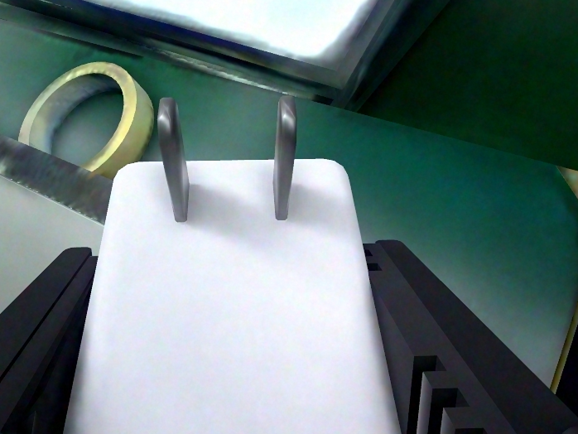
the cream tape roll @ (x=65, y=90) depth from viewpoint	12.9 in.
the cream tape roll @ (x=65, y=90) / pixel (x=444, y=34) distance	11.5 in.
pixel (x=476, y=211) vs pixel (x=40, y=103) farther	Pixel (x=40, y=103).
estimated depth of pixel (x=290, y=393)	1.9 in.
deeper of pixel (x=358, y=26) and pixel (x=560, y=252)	Pixel (x=358, y=26).
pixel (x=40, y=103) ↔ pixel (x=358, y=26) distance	9.1 in.
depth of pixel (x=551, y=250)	8.7 in.
